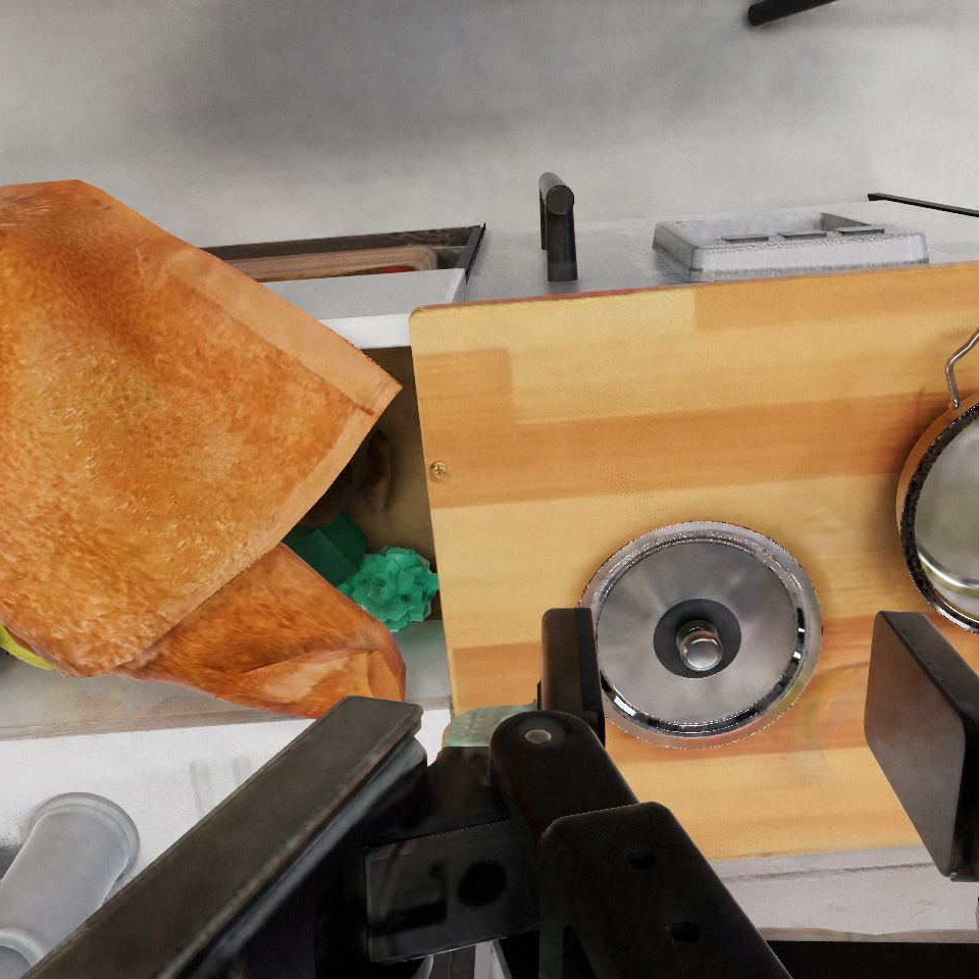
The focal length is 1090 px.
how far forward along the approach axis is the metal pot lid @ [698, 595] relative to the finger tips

24.8 cm

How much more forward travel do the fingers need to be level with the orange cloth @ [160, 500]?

22.3 cm

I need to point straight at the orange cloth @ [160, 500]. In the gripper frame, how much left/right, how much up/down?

16.7 cm left, 4.4 cm down

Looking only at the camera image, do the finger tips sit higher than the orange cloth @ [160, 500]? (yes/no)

No

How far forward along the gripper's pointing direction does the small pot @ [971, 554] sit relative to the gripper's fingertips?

25.3 cm

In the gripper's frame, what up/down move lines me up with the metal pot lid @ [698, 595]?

9.1 cm down

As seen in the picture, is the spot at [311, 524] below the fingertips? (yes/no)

No

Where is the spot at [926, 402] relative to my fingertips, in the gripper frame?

11.6 cm right, 1.4 cm down, 25.2 cm forward

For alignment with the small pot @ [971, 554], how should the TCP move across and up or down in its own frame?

14.0 cm right, 7.5 cm down

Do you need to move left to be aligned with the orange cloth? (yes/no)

Yes

